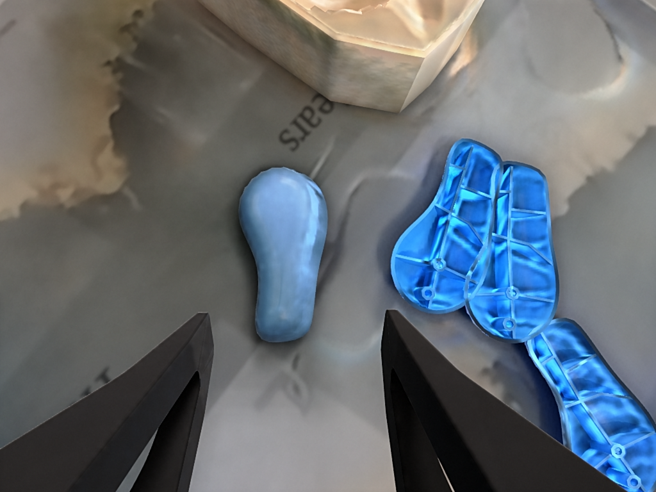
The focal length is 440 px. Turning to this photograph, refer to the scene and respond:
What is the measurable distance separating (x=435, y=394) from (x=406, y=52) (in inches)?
4.72

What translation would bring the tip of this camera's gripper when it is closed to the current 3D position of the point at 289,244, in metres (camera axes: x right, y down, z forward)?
(-0.007, -0.023, 0.058)

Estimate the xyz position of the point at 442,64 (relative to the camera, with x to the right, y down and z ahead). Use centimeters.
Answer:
(4.8, -7.7, 18.5)

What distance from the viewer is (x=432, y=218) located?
18.5cm

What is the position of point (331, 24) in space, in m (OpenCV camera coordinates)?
(0.001, -0.075, 0.149)

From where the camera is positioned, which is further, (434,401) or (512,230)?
(512,230)

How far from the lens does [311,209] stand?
0.178 m

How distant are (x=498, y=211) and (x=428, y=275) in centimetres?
4.2

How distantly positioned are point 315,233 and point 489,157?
8.0 centimetres

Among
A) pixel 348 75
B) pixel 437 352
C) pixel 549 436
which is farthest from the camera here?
pixel 348 75

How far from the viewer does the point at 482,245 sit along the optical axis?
17.8 centimetres

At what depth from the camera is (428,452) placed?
9.4 centimetres

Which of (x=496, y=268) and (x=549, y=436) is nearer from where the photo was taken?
(x=549, y=436)

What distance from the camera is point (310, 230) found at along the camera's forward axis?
6.98 inches

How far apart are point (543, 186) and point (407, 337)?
12.2cm

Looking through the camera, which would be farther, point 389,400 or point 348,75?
point 348,75

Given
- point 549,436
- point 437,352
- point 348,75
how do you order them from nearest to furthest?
1. point 549,436
2. point 437,352
3. point 348,75

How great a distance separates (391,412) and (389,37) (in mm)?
119

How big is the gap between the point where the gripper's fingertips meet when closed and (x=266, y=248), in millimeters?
65

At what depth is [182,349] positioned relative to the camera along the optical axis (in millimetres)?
90

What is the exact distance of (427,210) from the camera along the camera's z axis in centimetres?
17.7

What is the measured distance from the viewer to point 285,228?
174 millimetres

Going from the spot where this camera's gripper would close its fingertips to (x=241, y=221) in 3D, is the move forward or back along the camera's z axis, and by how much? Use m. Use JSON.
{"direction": "forward", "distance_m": 0.067}

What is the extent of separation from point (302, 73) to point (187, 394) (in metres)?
0.141

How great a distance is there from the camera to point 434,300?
18.0cm

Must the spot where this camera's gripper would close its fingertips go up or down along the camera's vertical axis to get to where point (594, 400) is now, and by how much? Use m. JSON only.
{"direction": "down", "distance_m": 0.041}

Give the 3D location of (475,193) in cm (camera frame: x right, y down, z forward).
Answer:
(6.1, -2.2, 18.0)
